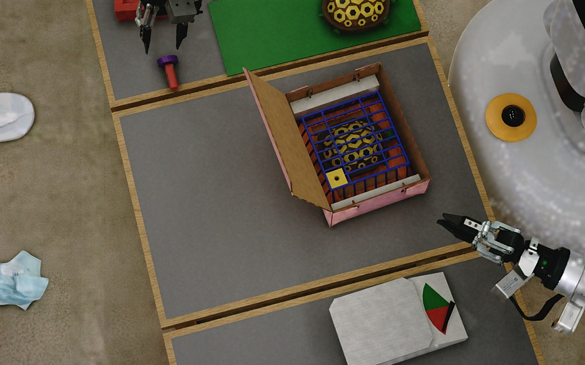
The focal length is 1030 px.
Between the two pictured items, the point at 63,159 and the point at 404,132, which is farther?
the point at 63,159

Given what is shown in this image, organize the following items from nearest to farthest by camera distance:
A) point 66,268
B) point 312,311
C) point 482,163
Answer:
point 312,311, point 482,163, point 66,268

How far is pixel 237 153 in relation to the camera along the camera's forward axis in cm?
187.1

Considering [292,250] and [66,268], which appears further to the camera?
[66,268]

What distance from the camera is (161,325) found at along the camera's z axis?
5.799ft

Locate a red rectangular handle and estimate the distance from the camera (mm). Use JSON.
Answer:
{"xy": [171, 75], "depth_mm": 1895}

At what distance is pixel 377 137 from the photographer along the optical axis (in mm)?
1833

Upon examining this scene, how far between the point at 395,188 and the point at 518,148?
250 mm

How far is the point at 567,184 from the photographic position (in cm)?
183.7

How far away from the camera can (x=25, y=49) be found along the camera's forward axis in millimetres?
2203

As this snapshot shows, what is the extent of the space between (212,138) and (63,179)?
403mm

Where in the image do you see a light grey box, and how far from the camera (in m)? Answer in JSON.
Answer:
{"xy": [363, 325], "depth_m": 1.686}

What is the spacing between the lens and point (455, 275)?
1.800 m

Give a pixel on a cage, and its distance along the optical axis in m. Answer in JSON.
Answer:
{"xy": [333, 184], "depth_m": 1.781}

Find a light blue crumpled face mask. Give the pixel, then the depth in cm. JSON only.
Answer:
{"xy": [18, 282], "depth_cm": 202.2}

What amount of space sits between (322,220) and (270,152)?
0.523ft

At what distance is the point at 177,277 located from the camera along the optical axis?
179.6cm

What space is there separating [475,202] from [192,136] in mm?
528

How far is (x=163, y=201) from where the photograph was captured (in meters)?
1.841

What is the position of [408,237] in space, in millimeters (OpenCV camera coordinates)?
(206, 98, 1822)

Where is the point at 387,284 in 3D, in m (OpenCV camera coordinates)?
(0.158, 0.170, 1.708)
